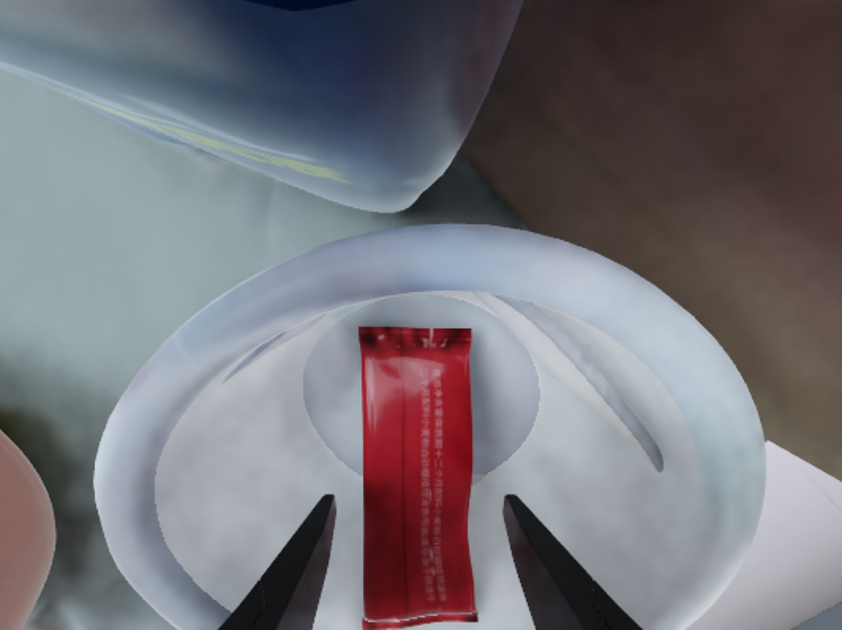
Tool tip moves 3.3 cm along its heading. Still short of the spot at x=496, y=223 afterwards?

Yes.

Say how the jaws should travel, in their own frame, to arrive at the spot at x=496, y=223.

3.6 cm to the right, then 10.2 cm up, then 5.6 cm forward.

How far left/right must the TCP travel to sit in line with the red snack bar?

0.2 cm to the right.

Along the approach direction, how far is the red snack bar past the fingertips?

Approx. 0.9 cm.

